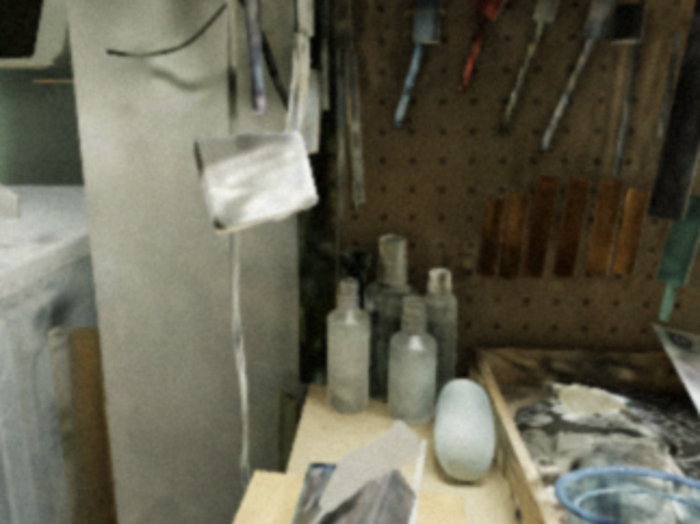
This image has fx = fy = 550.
depth gap the spot at pixel x=131, y=46 vs the silver rectangular block at pixel x=258, y=165:
7.8 inches
lens-to-spot at pixel x=657, y=83 distance:
17.7 inches
deeper of the spot at pixel x=685, y=83 and the spot at pixel x=235, y=425:
the spot at pixel x=235, y=425
camera-to-spot at pixel x=29, y=1 distance:
48.2 inches
the spot at pixel x=29, y=1 to the spot at pixel x=685, y=83 dist:
54.9 inches
the spot at pixel x=68, y=154 range from camera:
56.4 inches
point-to-point distance the silver rectangular block at pixel x=258, y=165–the spot at pixel x=657, y=83:
13.8 inches
estimated 3D distance, the spot at pixel x=68, y=154 to the spot at pixel x=235, y=425:
45.4 inches
